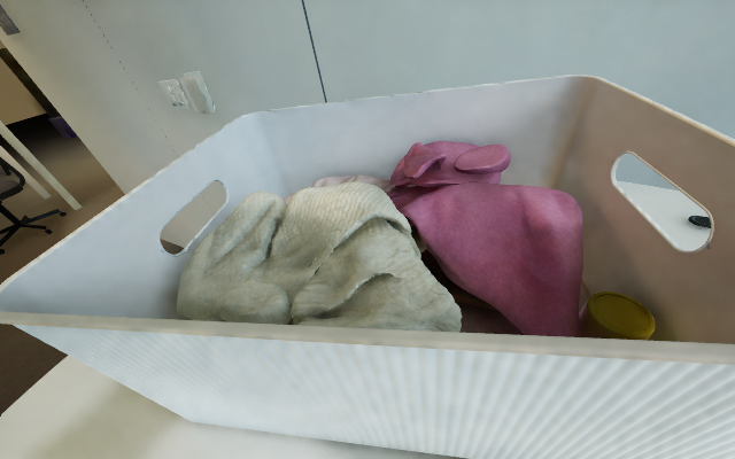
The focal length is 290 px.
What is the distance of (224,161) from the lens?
12.35 inches

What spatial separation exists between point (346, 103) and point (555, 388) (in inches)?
12.48

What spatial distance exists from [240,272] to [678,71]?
2.318 feet

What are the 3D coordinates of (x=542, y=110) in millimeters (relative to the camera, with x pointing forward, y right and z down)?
(303, 186, -126)

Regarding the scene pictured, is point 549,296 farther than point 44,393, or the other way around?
point 44,393

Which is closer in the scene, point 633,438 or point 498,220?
point 633,438

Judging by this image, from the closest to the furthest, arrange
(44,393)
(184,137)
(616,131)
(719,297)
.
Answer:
(719,297)
(616,131)
(44,393)
(184,137)

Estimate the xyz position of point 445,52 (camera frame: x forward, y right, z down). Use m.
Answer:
(0.601, 0.163, -0.372)

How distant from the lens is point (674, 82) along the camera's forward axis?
18.57 inches

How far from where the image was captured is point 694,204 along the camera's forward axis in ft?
1.127

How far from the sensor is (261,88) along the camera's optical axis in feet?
2.949

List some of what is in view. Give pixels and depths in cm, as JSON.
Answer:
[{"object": "pink cloth", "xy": [518, 259], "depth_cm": 21.0}]

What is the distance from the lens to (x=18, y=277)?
0.505 ft

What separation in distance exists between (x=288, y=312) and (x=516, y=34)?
0.632 metres

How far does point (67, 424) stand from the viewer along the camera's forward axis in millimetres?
250

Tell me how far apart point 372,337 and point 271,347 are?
4.6 centimetres

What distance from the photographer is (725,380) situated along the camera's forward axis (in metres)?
0.087

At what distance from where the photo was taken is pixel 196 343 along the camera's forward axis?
12.2 cm
